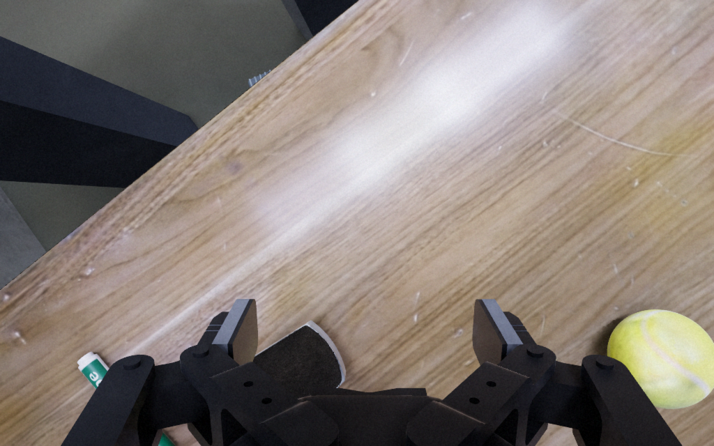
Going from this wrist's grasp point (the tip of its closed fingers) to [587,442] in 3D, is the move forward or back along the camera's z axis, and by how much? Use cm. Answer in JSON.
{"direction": "back", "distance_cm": 6.1}

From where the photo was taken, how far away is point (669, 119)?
14.55 inches

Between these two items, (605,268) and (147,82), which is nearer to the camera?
(605,268)

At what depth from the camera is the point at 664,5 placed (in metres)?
0.367

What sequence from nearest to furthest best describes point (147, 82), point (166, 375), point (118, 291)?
point (166, 375)
point (118, 291)
point (147, 82)

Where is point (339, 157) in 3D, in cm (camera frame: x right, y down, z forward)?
(-1.3, -5.1, 39.1)

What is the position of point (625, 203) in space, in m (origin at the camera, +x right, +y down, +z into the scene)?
(0.203, -0.014, 0.374)

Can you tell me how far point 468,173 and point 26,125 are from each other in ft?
1.918

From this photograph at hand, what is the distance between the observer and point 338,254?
394mm

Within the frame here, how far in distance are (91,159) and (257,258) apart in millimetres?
585

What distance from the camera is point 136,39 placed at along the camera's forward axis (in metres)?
1.295

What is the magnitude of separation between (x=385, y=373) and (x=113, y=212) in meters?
0.258

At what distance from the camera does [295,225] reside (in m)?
0.396

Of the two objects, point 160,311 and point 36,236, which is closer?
point 160,311

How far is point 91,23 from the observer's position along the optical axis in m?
1.303

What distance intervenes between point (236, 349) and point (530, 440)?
3.69 inches

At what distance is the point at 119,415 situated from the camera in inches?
4.79

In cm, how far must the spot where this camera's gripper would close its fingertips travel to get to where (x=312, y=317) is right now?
20.4

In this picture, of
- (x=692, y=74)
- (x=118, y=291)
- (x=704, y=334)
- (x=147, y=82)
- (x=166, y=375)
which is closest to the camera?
(x=166, y=375)

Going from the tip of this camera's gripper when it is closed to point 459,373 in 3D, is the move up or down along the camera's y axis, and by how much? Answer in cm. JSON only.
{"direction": "down", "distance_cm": 8.2}

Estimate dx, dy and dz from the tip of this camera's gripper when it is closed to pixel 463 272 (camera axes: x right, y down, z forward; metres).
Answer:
(0.080, 0.001, 0.185)

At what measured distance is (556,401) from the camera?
0.476ft

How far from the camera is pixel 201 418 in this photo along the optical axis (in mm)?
149

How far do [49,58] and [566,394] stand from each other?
0.883 m

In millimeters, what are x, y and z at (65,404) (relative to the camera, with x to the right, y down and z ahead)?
(-246, 153, 419)

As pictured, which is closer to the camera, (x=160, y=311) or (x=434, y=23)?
(x=434, y=23)

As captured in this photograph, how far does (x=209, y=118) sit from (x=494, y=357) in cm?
124.0
